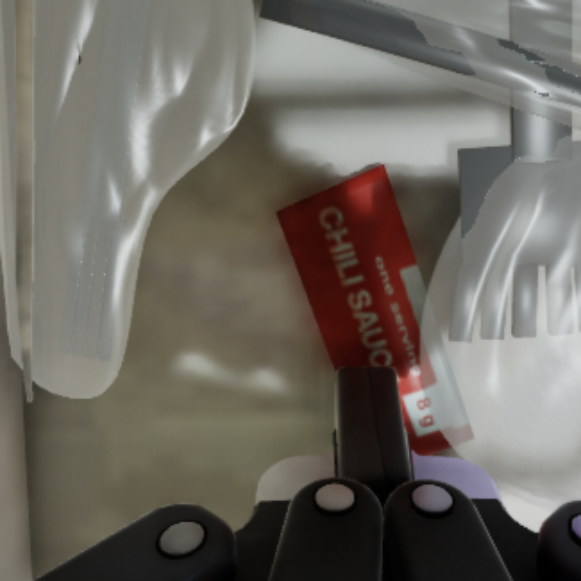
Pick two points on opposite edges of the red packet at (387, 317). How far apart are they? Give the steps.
True size ≈ 2.4 cm
Opposite edges: (323, 341), (425, 303)
Size in the image = √((425 - 323)² + (341 - 303)²) = 109 px
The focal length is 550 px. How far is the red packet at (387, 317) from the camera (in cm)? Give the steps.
Distance from the camera = focal length × true size / size in the image = 550 × 2.4 / 109 = 12.1 cm
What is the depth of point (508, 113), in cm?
11.7
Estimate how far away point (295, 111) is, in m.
0.12
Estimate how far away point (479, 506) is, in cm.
7.5
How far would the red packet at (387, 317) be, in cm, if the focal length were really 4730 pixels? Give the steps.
Distance from the camera = focal length × true size / size in the image = 4730 × 2.4 / 109 = 104.1 cm
